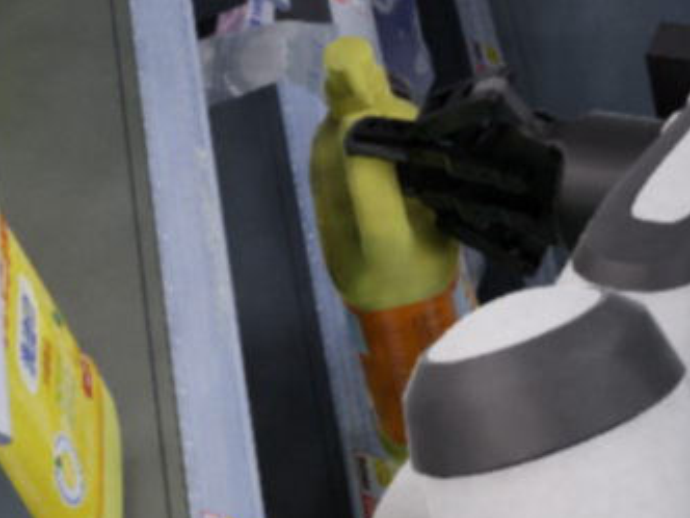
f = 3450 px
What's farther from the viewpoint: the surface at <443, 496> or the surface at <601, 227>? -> surface at <601, 227>
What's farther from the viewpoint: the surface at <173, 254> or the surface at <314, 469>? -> surface at <314, 469>
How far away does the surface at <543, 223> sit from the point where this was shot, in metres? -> 1.77
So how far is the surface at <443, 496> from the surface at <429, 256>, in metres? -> 0.58
